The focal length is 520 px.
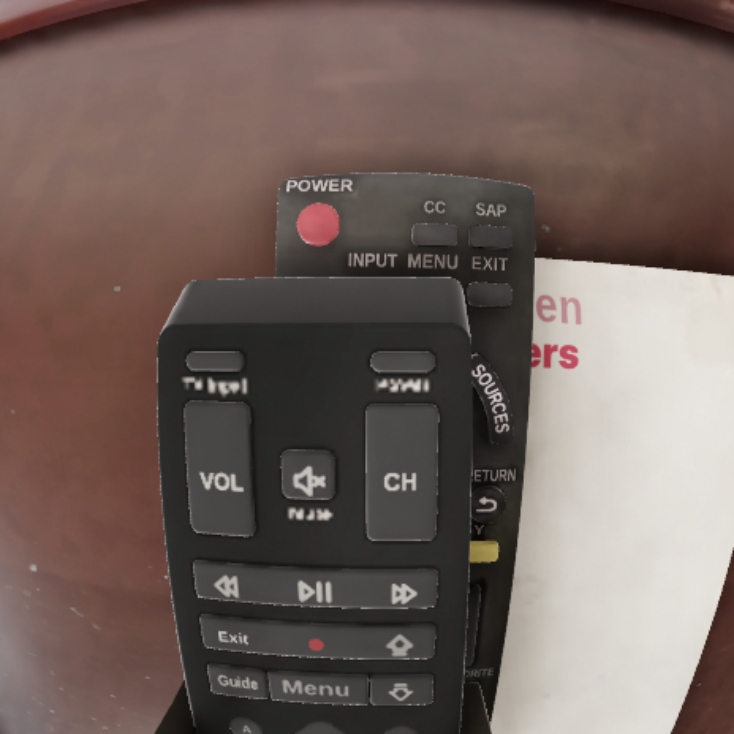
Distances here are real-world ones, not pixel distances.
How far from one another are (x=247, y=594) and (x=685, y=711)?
174mm

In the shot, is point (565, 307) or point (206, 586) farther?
point (565, 307)

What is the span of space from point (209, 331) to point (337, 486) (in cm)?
2.8

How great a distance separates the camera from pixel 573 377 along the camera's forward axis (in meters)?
0.116

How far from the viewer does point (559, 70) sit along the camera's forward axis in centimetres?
11.7

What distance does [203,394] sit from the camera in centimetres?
6.9

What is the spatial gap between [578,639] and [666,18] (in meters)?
0.187

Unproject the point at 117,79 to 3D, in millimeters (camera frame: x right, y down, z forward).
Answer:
(-74, -83, 122)

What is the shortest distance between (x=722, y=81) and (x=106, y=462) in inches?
8.51

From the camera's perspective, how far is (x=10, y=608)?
141 millimetres

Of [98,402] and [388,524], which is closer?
[388,524]

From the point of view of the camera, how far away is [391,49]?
0.119 metres

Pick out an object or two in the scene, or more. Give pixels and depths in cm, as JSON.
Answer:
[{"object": "dark grey remote", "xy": [372, 594], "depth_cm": 6.9}]

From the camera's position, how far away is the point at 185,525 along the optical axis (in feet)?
0.230

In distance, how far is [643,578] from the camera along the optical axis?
0.394 feet

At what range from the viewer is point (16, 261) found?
12.9cm

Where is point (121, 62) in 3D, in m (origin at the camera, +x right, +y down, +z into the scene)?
(-0.074, -0.089, 0.122)

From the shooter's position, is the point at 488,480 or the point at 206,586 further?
the point at 488,480
